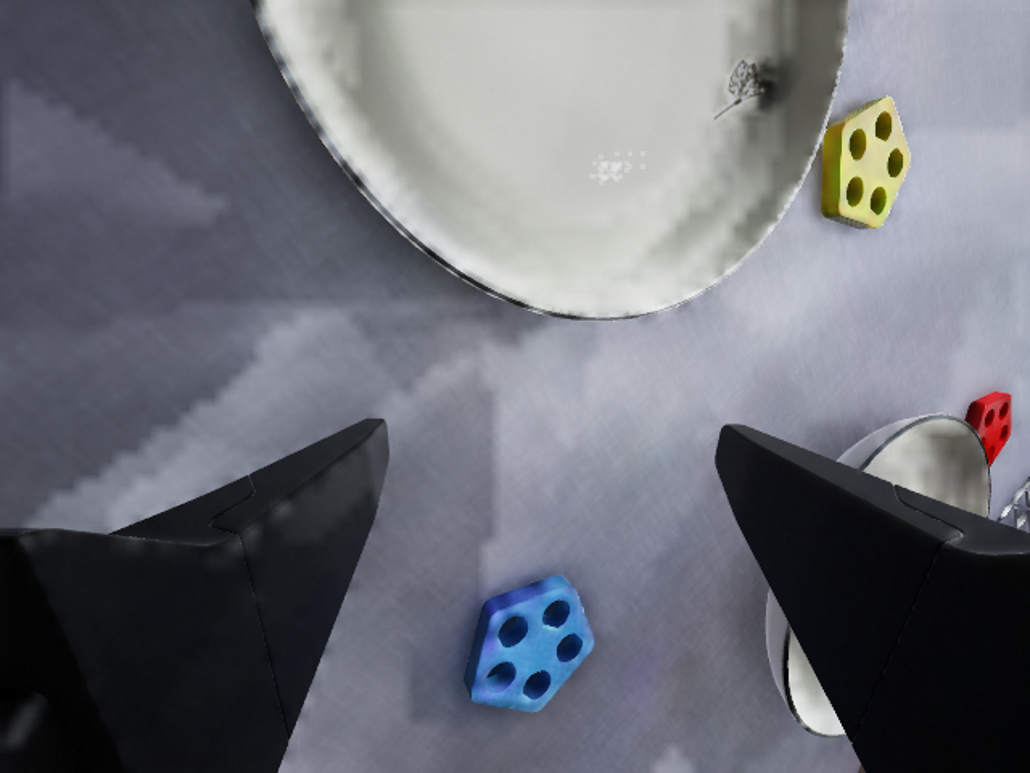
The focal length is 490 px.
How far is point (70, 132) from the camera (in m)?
0.106
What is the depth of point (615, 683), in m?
0.221
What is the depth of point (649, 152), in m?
0.163
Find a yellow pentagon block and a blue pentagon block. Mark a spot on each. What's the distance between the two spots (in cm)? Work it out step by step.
Yellow pentagon block: pixel (876, 161), depth ≈ 21.5 cm
Blue pentagon block: pixel (509, 646), depth ≈ 17.9 cm
Gap in the image plane ≈ 24.9 cm
Depth gap = 21.5 − 17.9 = 3.6 cm
Distance = √(gap in the image plane² + depth gap²) = √(24.9² + 3.6²) = 25.2 cm
